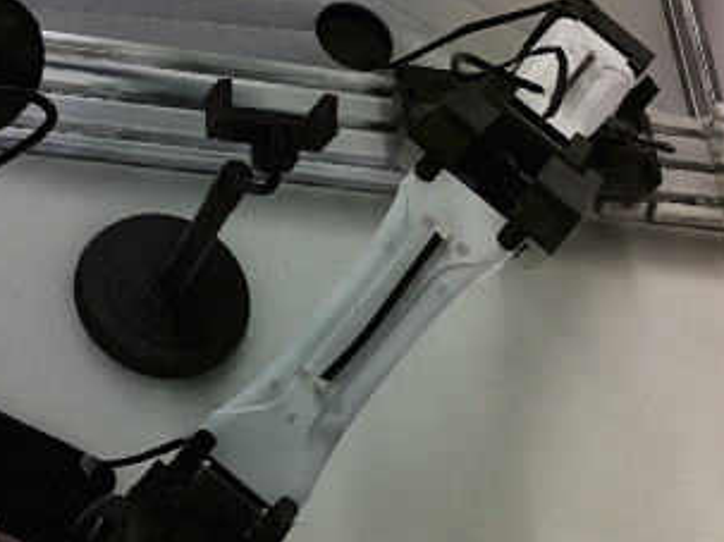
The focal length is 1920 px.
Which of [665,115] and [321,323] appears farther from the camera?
[665,115]

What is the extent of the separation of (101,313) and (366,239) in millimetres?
210

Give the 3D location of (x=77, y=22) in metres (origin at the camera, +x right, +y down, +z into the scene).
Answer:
(-0.192, -0.168, 1.296)

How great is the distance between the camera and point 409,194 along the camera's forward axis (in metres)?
0.93

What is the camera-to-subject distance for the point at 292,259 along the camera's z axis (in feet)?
4.13

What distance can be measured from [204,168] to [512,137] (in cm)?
32.5

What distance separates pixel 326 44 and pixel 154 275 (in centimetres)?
28.3

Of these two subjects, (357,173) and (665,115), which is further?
(665,115)

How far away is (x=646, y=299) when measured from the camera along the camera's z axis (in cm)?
135.6

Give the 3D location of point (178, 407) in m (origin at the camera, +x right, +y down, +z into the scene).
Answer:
(-0.113, 0.083, 1.170)

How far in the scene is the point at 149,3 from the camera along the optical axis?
1.33m

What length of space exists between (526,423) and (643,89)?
23.1cm

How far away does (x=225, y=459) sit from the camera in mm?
911

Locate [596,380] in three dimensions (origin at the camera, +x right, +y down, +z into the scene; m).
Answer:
(0.159, 0.075, 1.303)

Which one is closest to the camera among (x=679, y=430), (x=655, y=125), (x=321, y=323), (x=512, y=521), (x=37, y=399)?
(x=321, y=323)

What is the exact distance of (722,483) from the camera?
1.30m

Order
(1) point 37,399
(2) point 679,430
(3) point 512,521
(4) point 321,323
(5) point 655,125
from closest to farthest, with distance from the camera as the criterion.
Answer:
1. (4) point 321,323
2. (1) point 37,399
3. (3) point 512,521
4. (2) point 679,430
5. (5) point 655,125

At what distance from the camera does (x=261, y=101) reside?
129.7cm

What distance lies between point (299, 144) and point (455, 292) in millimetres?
174

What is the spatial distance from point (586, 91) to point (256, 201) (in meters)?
0.26

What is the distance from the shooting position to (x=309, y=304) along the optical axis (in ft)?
4.08

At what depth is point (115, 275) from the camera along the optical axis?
1.18 metres

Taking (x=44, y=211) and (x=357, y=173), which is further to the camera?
(x=357, y=173)
